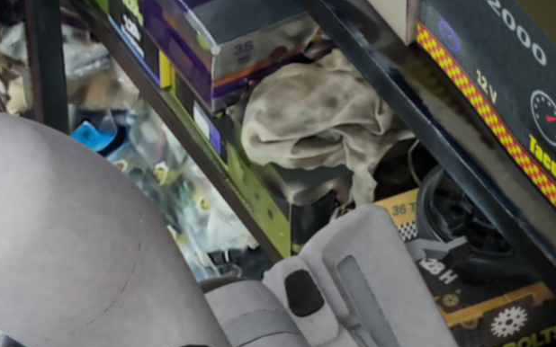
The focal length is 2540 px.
[INFO] which nearer the spot at pixel column 309, row 34 vs the spot at pixel column 49, row 289: The spot at pixel column 49, row 289.
[INFO] the spot at pixel column 181, row 192 depth: 242 centimetres.
[INFO] depth at the purple box near column 237, row 84: 201 centimetres.
[INFO] the spot at pixel column 204, row 292 / the purple box near column 237, row 84 distance: 45 centimetres.
[INFO] the spot at pixel column 204, row 292 depth value: 158 centimetres.
[INFO] the spot at pixel column 485, row 243 depth: 189 centimetres.
[INFO] depth at the spot at pixel column 366, row 112: 199 centimetres.
